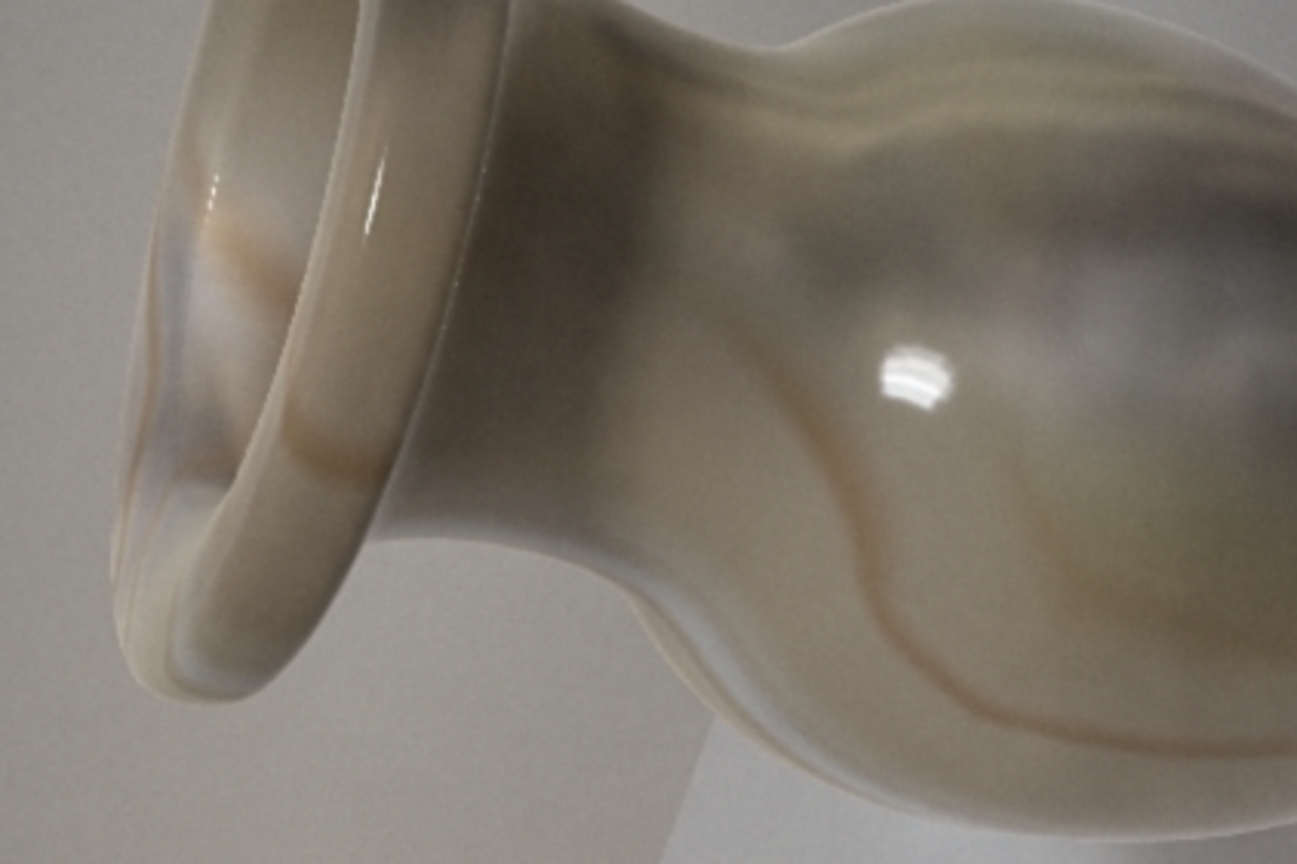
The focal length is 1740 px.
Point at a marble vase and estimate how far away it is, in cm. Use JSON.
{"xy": [942, 352], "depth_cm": 12.2}
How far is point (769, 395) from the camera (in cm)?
12.3
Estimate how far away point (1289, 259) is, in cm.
12.8
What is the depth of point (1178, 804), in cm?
14.6
